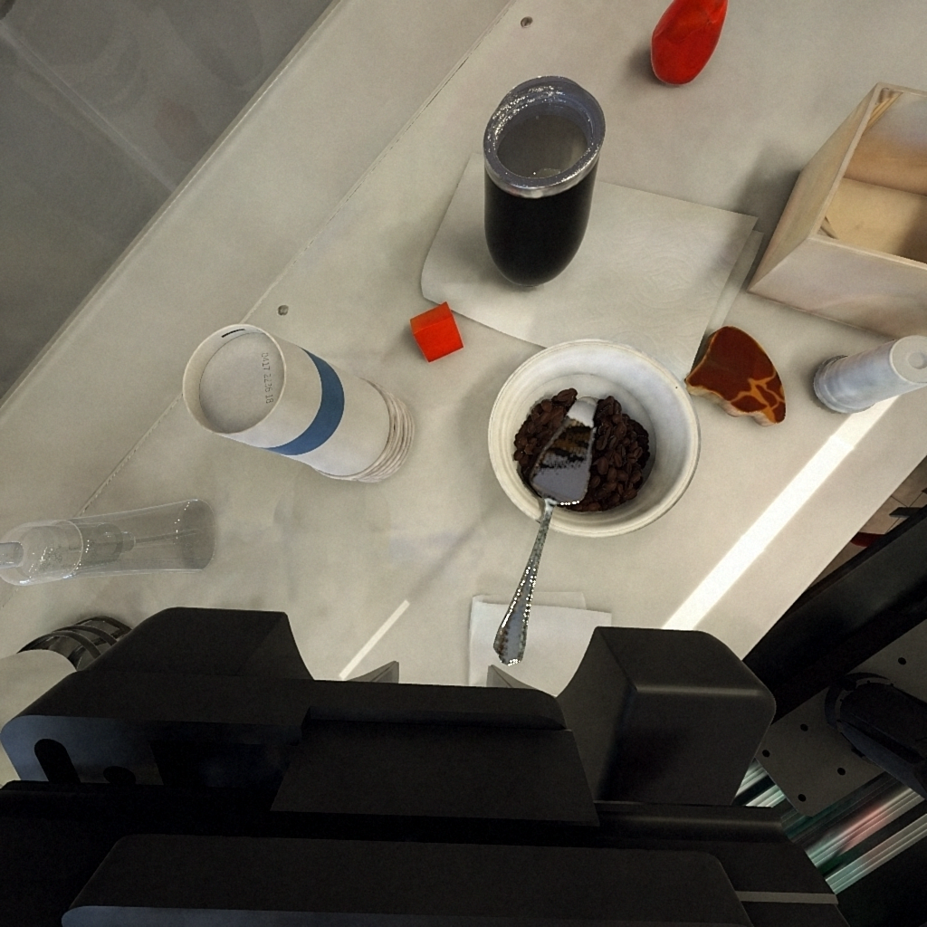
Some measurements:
### Work out how far the gripper fingertips are from the black tumbler at [529, 233].
(A) 54.1 centimetres
(B) 29.3 centimetres
B

### Is the white bowl at [638, 385] leftward or rightward of the gripper?
(A) left
(B) right
B

### How should the jaws travel relative to themselves to get to the spatula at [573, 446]?
(A) 10.4 centimetres to the left, 6.3 centimetres up, 15.8 centimetres forward
(B) 10.4 centimetres to the left, 6.3 centimetres down, 15.8 centimetres forward
(C) 10.4 centimetres to the right, 6.3 centimetres up, 15.8 centimetres forward
(D) 10.4 centimetres to the right, 6.3 centimetres down, 15.8 centimetres forward
C

### From the wrist camera, does the clear plastic bottle at [192, 539] show up left or right of the gripper?
(A) right
(B) left
B

### To point the jaws dead-on at the tumbler lid, how much should they move horizontally and vertically in the gripper frame?
(A) 6.0 centimetres to the left, 28.4 centimetres down
(B) 6.0 centimetres to the left, 28.4 centimetres up
(C) 6.0 centimetres to the right, 28.4 centimetres up
(D) 6.0 centimetres to the right, 28.4 centimetres down
C

### In gripper-forward terms, how far away is the tumbler lid from the tips?
(A) 40.0 centimetres
(B) 26.0 centimetres
(C) 16.9 centimetres
(D) 61.6 centimetres
C

### How much should the end effector move right or left, up or down, and forward or back to get to the surface at [171, 187]?
(A) 23.7 centimetres to the right, 27.4 centimetres down, 21.8 centimetres forward
(B) 23.7 centimetres to the left, 27.4 centimetres up, 21.8 centimetres forward
(C) 23.7 centimetres to the left, 27.4 centimetres down, 21.8 centimetres forward
(D) 23.7 centimetres to the right, 27.4 centimetres up, 21.8 centimetres forward
B

